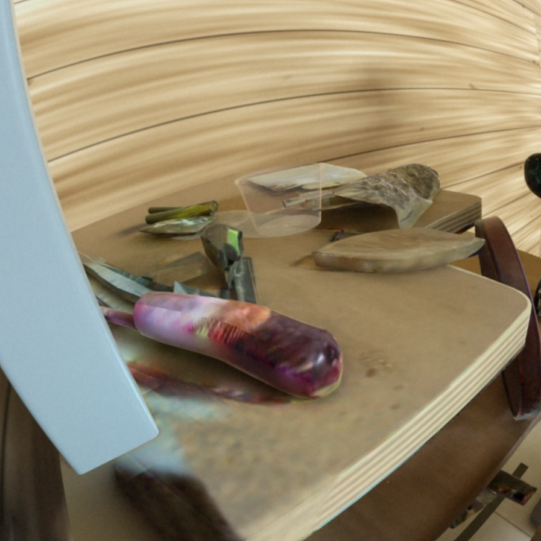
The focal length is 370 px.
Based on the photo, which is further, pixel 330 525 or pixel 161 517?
pixel 330 525

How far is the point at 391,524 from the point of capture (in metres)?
0.214

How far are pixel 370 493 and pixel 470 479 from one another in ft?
0.273

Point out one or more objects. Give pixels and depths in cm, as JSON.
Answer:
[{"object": "clear plastic beaker", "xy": [283, 214], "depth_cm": 27.5}, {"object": "wooden dish", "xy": [386, 257], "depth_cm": 19.4}, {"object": "purple rounded cylinder", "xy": [294, 351], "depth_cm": 11.9}]

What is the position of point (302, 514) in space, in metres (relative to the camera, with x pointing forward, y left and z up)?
(0.087, -0.008, -0.068)

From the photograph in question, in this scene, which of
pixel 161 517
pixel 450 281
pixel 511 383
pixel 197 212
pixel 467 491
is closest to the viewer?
pixel 161 517

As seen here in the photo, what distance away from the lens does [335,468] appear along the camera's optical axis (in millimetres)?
94

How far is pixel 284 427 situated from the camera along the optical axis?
113 mm

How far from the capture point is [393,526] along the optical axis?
0.212 meters

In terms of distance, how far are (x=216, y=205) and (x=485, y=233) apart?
0.824ft

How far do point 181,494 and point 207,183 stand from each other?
0.603 m

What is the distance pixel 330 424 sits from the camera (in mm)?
110

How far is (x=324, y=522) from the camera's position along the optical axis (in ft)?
0.313

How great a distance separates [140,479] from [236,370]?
0.060m

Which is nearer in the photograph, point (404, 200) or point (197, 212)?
point (404, 200)

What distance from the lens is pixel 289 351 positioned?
0.391 ft

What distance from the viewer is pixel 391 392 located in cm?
11.7

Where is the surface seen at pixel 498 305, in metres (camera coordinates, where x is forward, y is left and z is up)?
(0.148, -0.105, -0.014)
